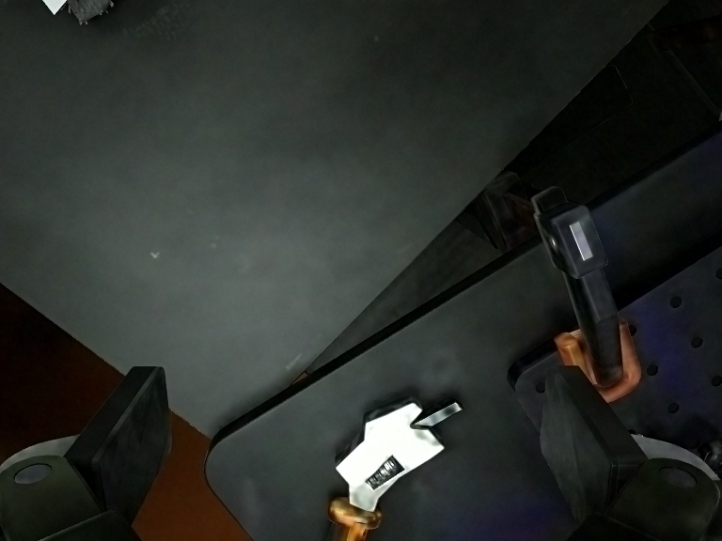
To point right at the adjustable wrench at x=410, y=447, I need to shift 1.0 inches to the right and 4.0 inches down.
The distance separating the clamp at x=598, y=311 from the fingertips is 5.7 inches.
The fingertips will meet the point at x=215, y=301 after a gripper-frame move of 2.8 inches to the left, 1.2 inches down and 5.7 inches forward.
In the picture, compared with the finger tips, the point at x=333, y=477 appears lower.
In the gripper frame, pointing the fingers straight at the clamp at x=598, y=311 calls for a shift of 4.0 inches to the right and 0.8 inches down.
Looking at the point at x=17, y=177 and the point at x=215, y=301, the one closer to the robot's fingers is the point at x=215, y=301.
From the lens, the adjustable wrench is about 11.9 inches away.
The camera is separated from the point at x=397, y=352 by 11.8 inches.
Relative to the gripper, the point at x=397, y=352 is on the right.
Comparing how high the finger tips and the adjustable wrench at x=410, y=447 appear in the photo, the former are higher.
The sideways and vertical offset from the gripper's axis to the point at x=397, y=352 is 0.7 inches to the right and 2.2 inches down.
